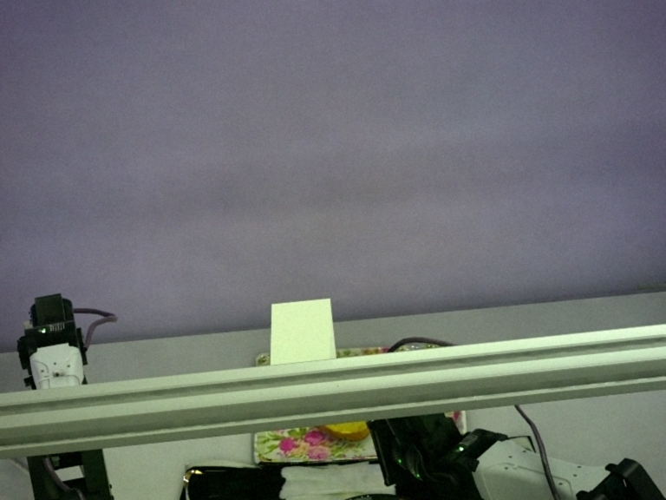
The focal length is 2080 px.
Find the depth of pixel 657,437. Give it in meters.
2.95 meters
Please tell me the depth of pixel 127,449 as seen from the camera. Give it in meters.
2.99 meters
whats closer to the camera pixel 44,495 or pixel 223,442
pixel 44,495
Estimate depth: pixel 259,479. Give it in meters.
2.91 meters
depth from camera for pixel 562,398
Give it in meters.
1.74 meters
